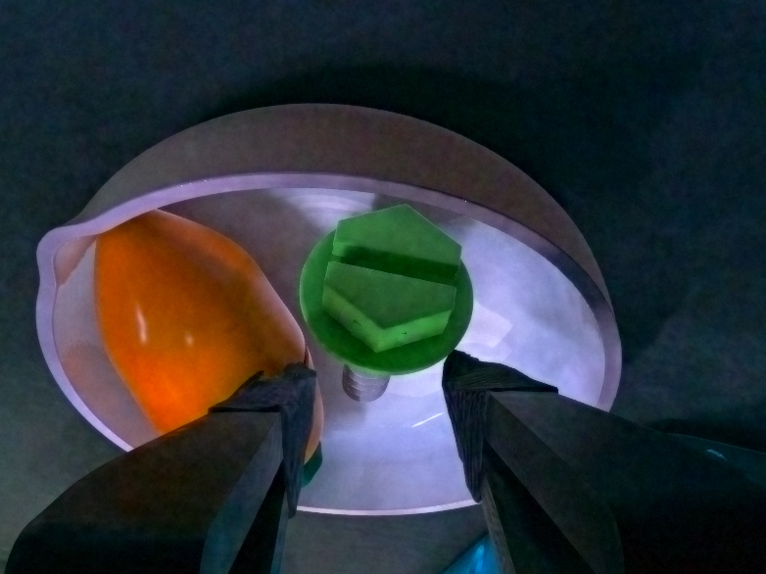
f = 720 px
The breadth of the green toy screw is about 31 millimeters.
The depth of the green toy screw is 135 millimeters.
